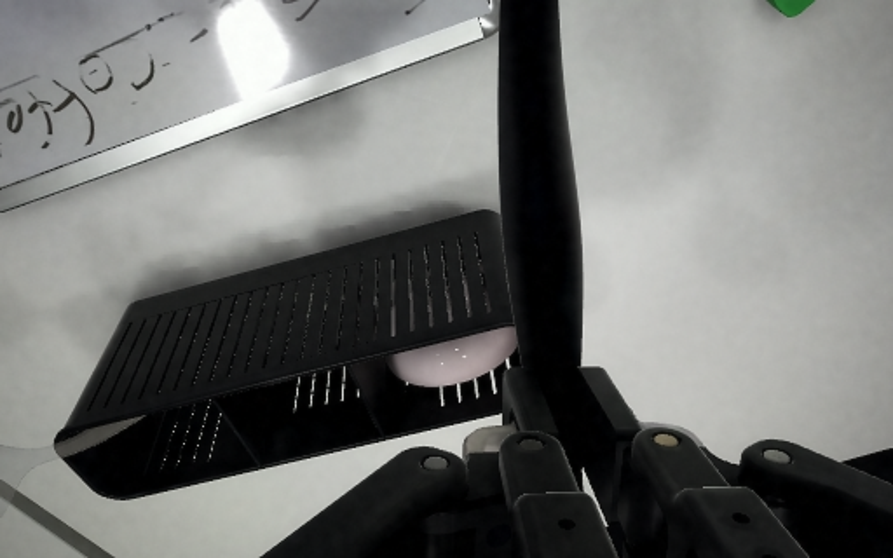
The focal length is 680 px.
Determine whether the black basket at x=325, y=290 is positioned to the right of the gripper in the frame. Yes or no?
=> No.
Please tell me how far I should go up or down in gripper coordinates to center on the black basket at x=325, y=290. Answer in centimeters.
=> down: 3.1
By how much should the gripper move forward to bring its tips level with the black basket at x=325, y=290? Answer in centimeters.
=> 21.7
